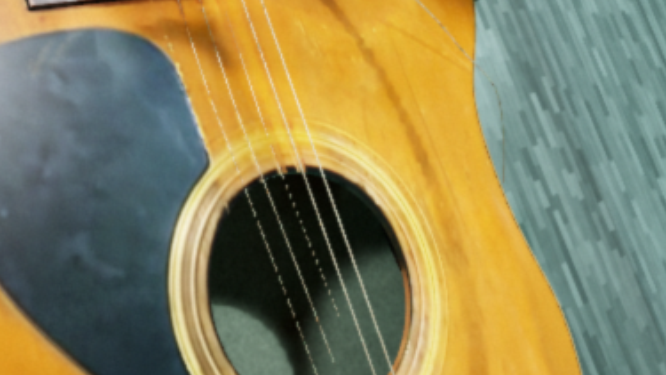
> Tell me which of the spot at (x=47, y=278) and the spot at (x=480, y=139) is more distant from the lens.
I'd go with the spot at (x=480, y=139).
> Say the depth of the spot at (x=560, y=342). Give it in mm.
Close to 370 millimetres.
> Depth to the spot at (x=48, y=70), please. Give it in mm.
About 239 millimetres.
